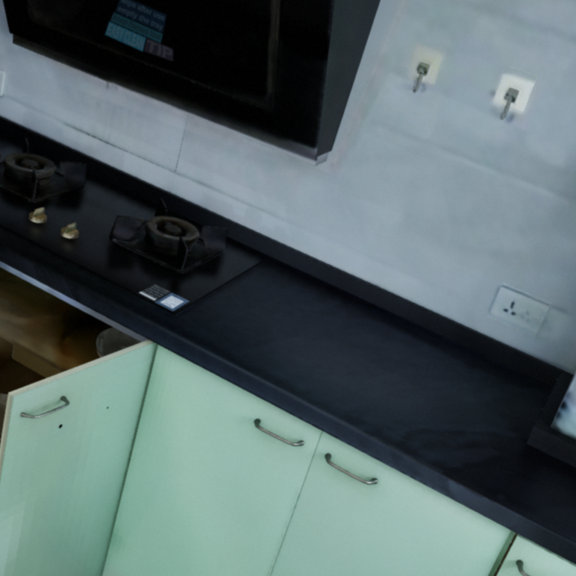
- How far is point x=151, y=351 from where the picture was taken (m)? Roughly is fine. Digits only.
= 1.9
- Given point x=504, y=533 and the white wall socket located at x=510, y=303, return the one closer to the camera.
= point x=504, y=533
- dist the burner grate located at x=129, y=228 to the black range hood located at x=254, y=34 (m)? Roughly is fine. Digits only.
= 0.5
